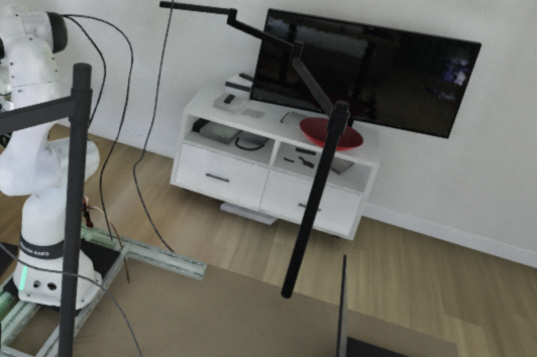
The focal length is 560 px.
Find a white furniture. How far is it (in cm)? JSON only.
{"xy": [207, 169], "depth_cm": 316.5}
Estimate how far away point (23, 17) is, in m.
1.348
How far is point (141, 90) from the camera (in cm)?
365.6
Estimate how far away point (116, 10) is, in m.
3.510
